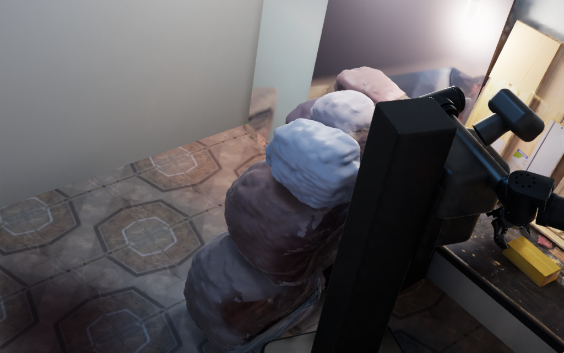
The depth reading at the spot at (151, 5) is 3.44 meters.
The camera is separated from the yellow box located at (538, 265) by 2.44 meters.
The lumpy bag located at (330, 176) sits 2.42 meters from the camera.
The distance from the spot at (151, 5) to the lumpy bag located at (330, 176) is 1.50 meters.
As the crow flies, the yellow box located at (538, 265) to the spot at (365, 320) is 0.62 meters.
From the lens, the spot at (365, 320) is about 2.34 meters away.
